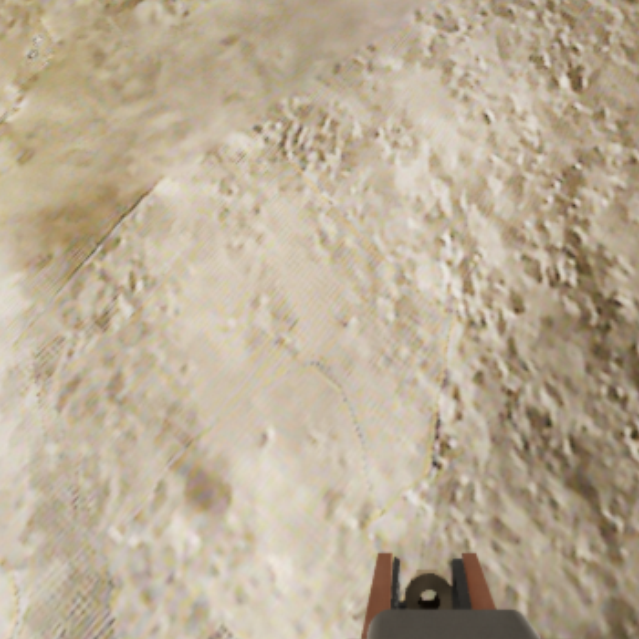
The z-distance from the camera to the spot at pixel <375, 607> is eleven centimetres.
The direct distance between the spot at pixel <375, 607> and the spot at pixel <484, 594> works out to three centimetres.
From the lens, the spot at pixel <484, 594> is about eleven centimetres away.
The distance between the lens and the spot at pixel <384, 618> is seven centimetres.
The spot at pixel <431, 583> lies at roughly thirteen centimetres from the camera.
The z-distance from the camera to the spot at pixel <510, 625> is six centimetres.
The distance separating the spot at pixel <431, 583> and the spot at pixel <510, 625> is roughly eight centimetres.
